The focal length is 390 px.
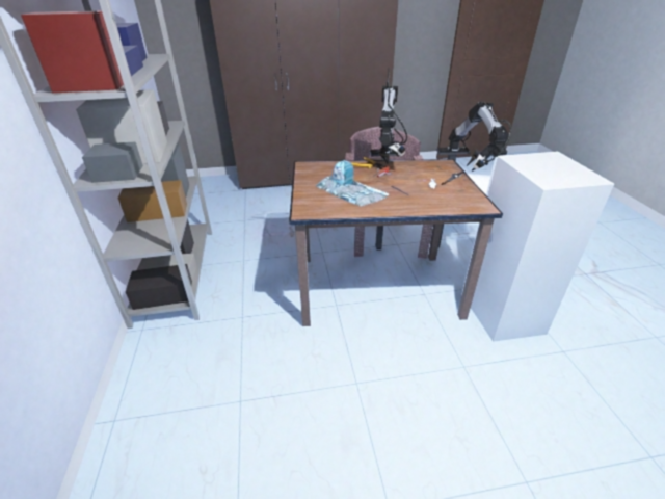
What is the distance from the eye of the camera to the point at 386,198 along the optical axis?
2.125 meters

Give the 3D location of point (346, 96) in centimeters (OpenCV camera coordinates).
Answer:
(12.7, -139.2, 353.7)

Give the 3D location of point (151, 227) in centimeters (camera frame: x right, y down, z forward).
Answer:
(-110.1, -13.6, 236.5)

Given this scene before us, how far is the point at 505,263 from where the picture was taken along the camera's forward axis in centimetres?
207.6

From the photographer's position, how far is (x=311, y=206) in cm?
205.6

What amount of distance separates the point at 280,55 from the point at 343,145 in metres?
0.975

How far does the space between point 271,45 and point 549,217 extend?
255.9 centimetres

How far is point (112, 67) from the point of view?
1.657 metres

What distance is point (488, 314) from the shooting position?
7.553 feet

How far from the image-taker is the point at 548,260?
1976 millimetres

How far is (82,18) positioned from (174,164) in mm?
988

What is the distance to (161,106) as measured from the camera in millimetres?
2421

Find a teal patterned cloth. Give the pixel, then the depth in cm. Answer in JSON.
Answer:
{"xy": [330, 184], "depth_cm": 220.8}

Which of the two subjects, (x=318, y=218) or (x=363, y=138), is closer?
(x=318, y=218)

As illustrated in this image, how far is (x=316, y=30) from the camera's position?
10.490ft

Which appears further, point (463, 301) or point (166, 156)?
point (463, 301)

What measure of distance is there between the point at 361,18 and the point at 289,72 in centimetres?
72.8

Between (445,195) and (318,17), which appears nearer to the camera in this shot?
(445,195)
